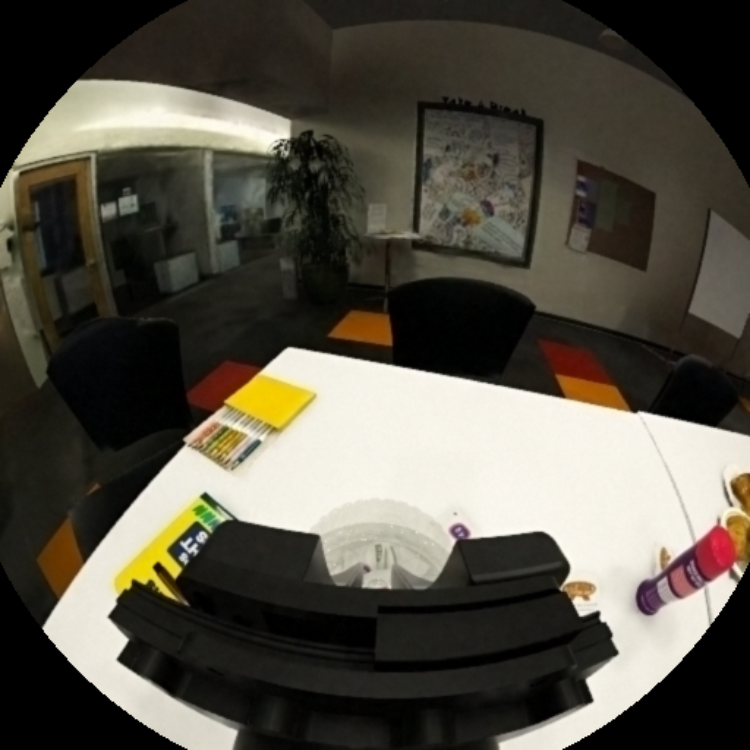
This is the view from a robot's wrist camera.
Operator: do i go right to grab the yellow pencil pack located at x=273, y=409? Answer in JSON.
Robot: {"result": false}
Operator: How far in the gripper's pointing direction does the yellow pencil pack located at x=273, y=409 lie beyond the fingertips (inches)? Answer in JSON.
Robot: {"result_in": 10.8}
